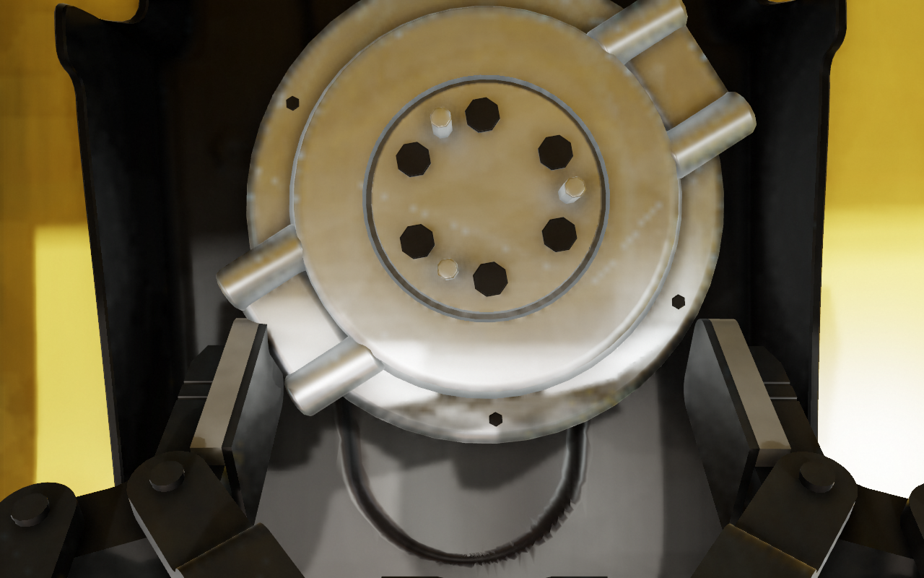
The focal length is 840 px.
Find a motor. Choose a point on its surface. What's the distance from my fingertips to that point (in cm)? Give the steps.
Where the fingertips would meet: at (483, 338), depth ≈ 17.4 cm
Motor: at (522, 241), depth ≈ 15.4 cm
Forward = object depth − fingertip depth = 15.4 − 17.4 = -2.0 cm
Right of the fingertips ≈ 0.7 cm
Down from the fingertips ≈ -1.9 cm
Distance = √(forward² + right² + down²) = √((-2.0)² + 0.7² + (-1.9)²) = 2.8 cm
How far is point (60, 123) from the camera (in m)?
0.21
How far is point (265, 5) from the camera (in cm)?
20.4
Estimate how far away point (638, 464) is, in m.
0.21
